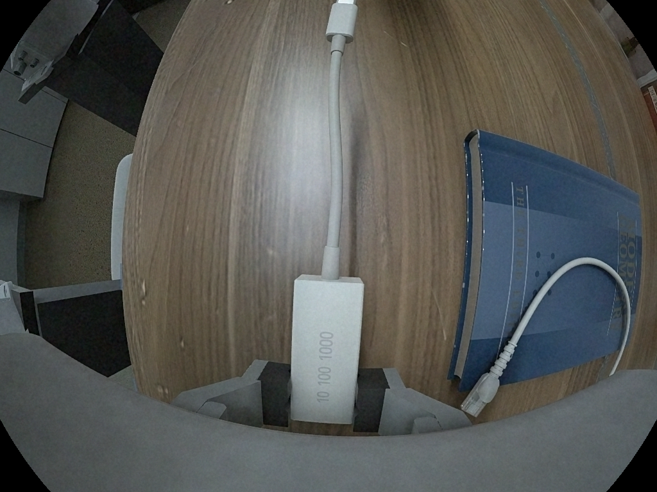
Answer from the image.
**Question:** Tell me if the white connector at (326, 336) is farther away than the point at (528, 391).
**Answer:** no

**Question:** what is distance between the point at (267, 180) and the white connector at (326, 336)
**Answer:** approx. 11.0 cm

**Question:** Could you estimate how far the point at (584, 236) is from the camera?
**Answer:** approx. 12.1 cm

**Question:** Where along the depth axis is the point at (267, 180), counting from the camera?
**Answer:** approx. 15.0 cm

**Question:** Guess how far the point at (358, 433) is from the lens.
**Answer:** approx. 14.6 cm

